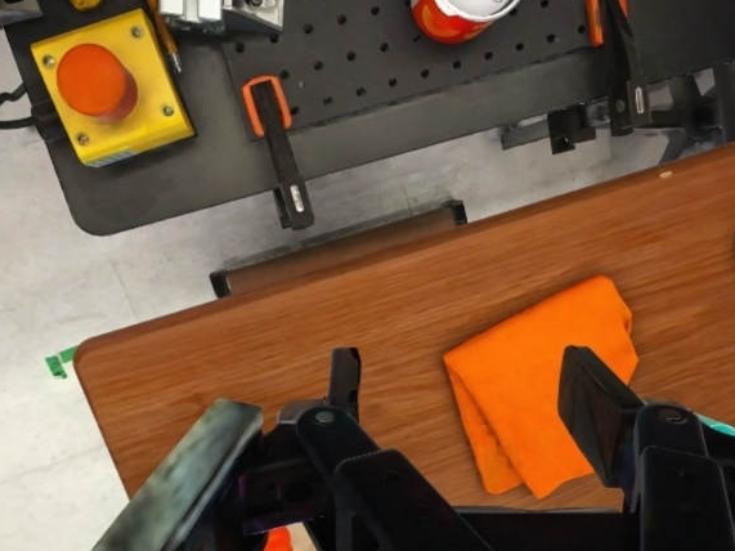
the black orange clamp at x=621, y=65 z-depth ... 0.449 meters.
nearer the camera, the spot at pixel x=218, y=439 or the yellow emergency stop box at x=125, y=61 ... The spot at pixel x=218, y=439.
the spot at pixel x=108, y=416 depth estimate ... 0.441 meters.
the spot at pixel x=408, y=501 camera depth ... 0.087 meters.
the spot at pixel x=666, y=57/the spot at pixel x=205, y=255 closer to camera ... The spot at pixel x=666, y=57.
